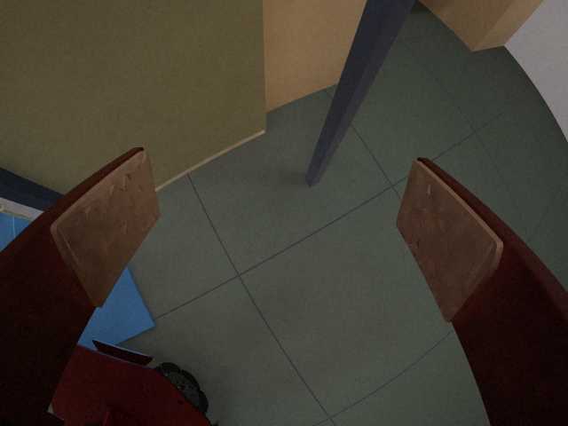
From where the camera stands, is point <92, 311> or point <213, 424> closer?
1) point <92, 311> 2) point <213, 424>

1)

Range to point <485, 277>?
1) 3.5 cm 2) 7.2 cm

1)

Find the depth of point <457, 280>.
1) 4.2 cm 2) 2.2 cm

1)

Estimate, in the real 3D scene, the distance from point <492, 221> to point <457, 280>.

1.4 cm.

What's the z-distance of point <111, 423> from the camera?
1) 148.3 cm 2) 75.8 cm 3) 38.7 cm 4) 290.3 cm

3)

